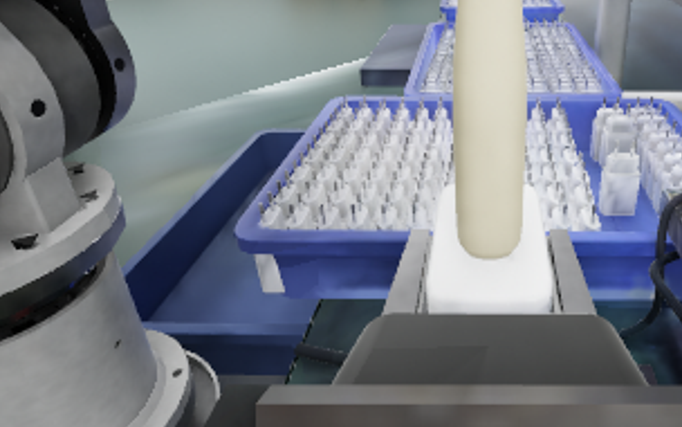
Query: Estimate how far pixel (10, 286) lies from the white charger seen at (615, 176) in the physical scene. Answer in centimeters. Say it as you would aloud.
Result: Forty-nine centimetres
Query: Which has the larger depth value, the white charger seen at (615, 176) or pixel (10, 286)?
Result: The white charger seen at (615, 176)
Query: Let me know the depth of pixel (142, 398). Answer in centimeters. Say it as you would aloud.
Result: Thirty-nine centimetres
